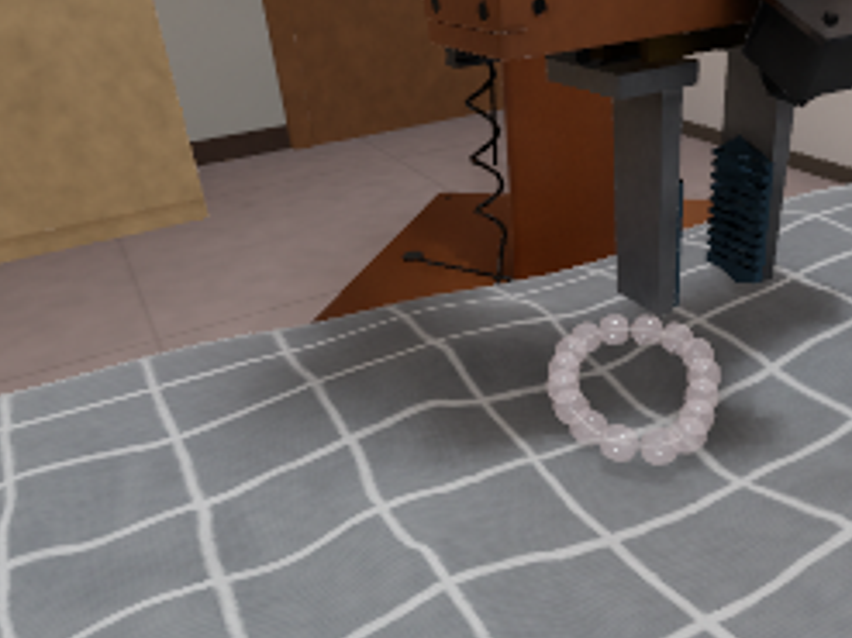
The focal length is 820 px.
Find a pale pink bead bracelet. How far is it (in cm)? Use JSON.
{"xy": [695, 422], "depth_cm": 24.2}
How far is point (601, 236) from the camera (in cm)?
87.2
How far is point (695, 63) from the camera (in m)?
0.21
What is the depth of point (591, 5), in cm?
19.0
